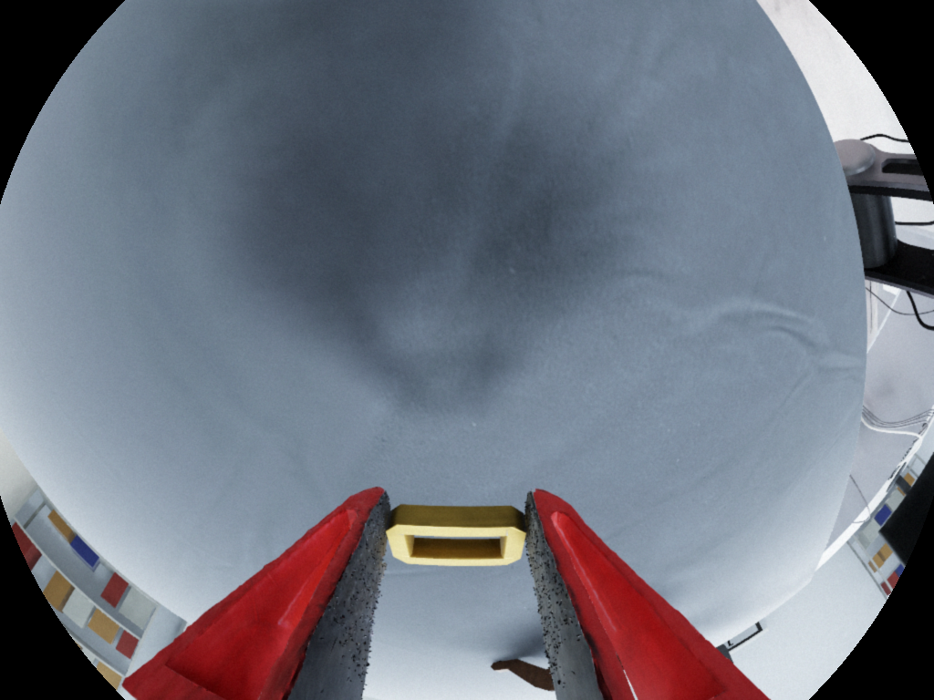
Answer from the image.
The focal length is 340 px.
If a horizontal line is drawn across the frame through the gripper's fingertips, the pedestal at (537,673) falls below it.
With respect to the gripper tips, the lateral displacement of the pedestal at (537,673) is 6.9cm to the right.
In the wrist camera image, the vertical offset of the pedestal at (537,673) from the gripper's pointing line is 28.6cm down.
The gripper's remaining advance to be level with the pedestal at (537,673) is 9.4cm.
